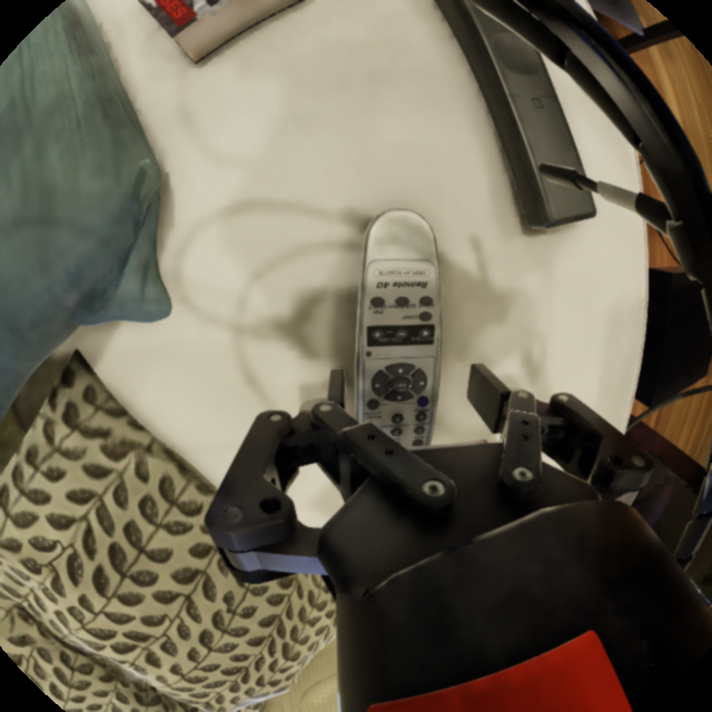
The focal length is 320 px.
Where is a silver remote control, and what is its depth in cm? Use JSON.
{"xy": [403, 317], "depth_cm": 15.2}
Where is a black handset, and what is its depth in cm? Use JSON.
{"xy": [535, 122], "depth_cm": 11.6}
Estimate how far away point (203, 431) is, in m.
0.19
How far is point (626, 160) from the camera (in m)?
0.15
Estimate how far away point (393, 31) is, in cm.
10.9
